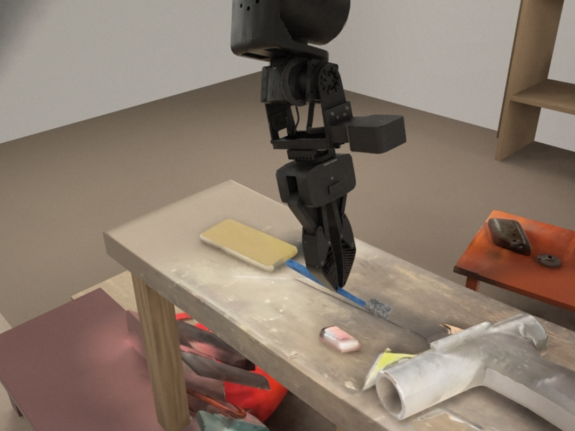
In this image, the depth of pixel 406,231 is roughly 222 cm.
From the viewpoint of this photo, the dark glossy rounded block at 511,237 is 174 cm away.
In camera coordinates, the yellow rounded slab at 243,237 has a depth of 90 cm.
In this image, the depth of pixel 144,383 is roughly 128 cm.
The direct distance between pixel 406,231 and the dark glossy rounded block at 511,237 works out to 52 cm.
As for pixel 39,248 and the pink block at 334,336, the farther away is pixel 39,248.
